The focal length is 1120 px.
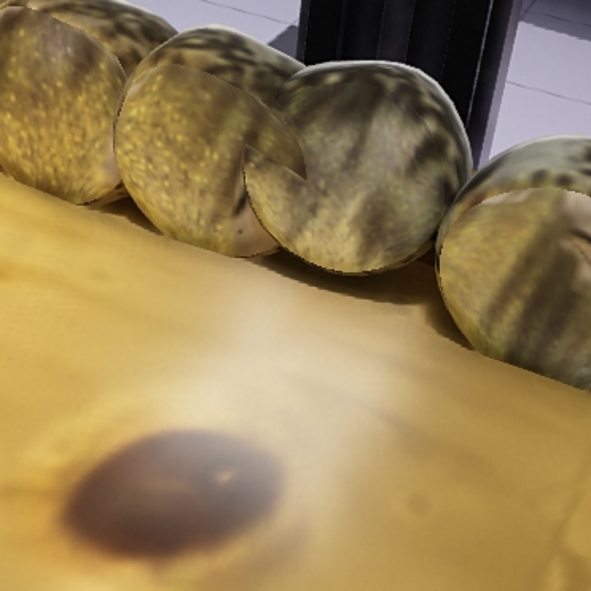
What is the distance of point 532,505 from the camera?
16.5cm

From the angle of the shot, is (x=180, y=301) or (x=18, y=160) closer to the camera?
(x=180, y=301)

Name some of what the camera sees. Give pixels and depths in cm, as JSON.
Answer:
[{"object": "speckled sushi slice", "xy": [403, 171], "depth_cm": 18.7}]

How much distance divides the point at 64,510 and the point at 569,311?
84 mm

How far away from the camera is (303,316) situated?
196mm

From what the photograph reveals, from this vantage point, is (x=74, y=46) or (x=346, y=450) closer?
(x=346, y=450)

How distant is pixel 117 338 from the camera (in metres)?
0.187

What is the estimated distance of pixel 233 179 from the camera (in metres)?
0.200

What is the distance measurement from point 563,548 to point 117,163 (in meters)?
0.105

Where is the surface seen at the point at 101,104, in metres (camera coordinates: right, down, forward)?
(-0.036, -0.035, 0.206)

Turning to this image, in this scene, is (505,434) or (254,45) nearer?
(505,434)

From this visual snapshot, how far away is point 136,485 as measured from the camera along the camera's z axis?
6.34 inches

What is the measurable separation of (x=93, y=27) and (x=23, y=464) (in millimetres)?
82

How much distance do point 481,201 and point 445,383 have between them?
0.031 meters

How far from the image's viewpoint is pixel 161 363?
0.182m

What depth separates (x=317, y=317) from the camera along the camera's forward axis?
19.6cm

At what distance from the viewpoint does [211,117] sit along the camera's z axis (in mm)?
195

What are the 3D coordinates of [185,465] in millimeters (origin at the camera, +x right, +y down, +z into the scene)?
(-16, 25, 165)
